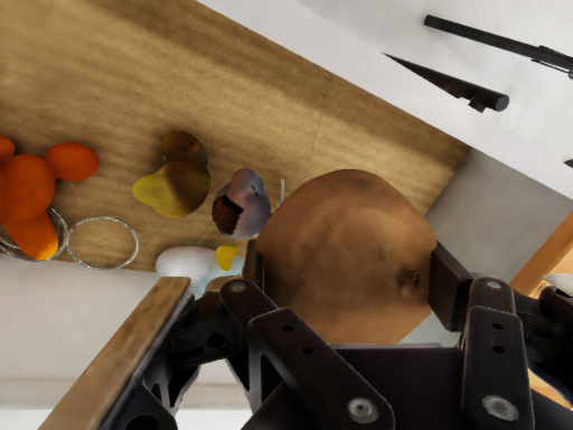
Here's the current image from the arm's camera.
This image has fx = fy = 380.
tcp to the silver wire ring at pixel [49, 211] along the approach axis, how far
(Unit: centimetres) Digits only.
3.2
Determine how far the end effector tips are from the orange plush toy at pixel [33, 186]. (Unit: centimetres) Digits only.
13.7
In the wrist view, how should the gripper be shifted to sit in line with the silver wire ring at pixel [49, 211]? (Unit: centimetres) Digits only. Positive means right and up.
[-14.3, 0.9]
